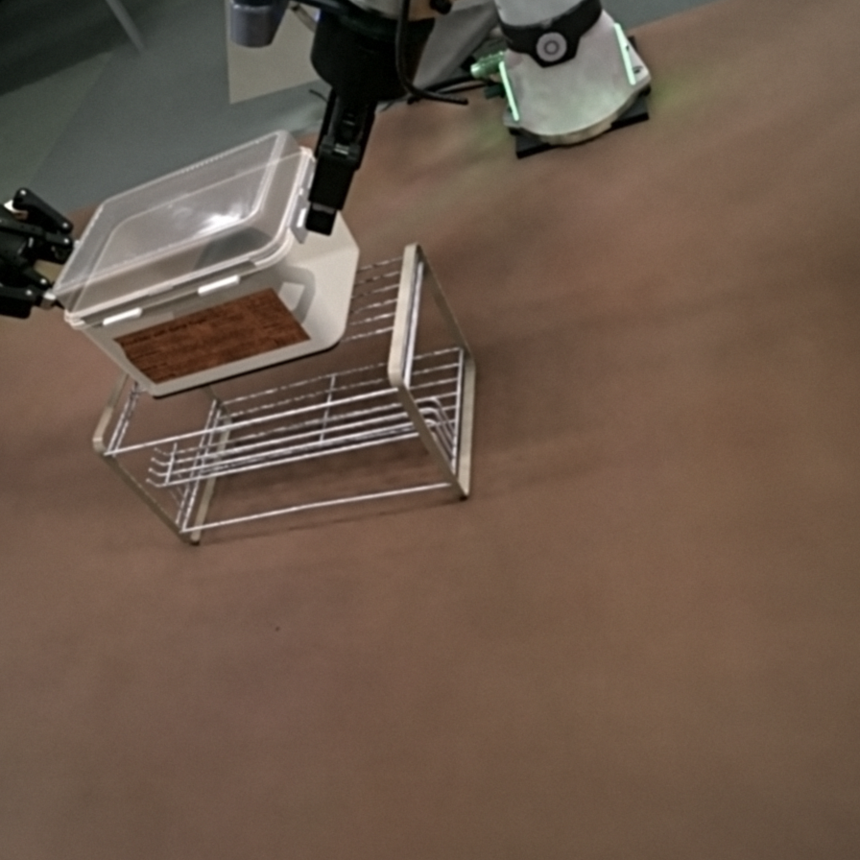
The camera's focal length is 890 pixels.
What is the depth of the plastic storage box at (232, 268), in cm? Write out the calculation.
Physical size: about 23.9 cm
Edges: (80, 329), (345, 223)
Apparent size = sqrt((345 - 80)^2 + (329 - 223)^2) = 285 px
Depth = focal length * physical size / apparent size = 890 * 23.9 / 285 = 74.6 cm
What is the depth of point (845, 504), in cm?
65.9
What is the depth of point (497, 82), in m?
1.269
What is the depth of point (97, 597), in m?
0.926
